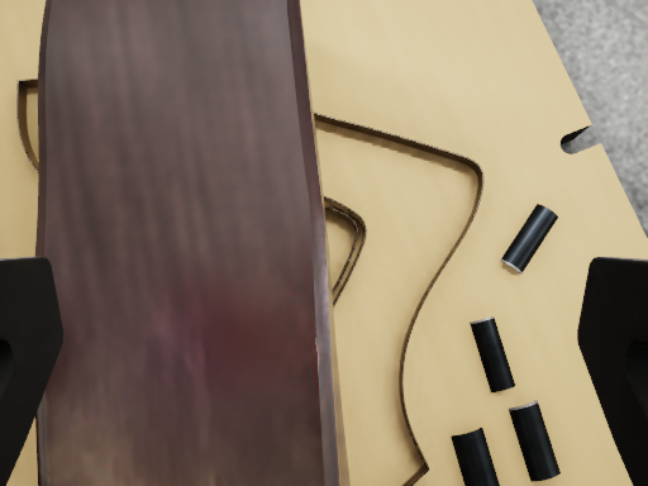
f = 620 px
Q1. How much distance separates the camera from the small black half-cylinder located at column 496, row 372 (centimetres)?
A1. 20.4

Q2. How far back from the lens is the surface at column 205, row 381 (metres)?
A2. 0.133

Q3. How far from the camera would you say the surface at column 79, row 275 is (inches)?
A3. 5.4

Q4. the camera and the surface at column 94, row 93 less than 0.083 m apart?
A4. no

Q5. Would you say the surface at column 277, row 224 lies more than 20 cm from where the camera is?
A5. no

